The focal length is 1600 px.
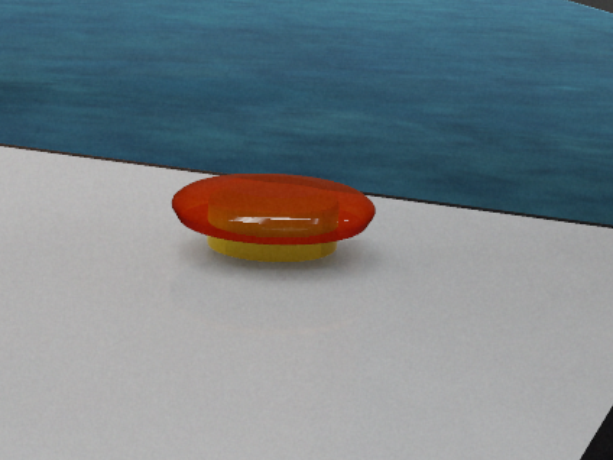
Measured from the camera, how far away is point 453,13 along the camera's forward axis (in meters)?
0.57

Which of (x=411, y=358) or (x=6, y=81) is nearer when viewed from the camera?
(x=411, y=358)

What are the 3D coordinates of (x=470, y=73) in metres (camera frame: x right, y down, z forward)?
(0.045, -0.043, 0.437)

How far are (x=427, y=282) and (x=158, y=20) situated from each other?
309 millimetres

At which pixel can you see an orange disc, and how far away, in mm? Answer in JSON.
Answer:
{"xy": [230, 222], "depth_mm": 214}

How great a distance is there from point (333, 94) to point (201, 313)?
198 millimetres

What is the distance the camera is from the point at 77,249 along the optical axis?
0.22 metres

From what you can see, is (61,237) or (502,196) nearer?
(61,237)

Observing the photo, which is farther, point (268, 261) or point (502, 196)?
point (502, 196)

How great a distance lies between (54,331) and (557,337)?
0.06m

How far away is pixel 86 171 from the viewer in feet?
0.89

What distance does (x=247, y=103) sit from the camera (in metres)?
0.37

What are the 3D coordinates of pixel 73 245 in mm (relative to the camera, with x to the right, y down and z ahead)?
(-33, 2, 227)

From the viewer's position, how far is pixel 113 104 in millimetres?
363

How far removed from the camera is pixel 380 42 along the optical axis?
0.49 metres

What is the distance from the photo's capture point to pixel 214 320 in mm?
196

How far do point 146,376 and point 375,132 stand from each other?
17.8 centimetres

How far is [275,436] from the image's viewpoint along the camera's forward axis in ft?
0.53
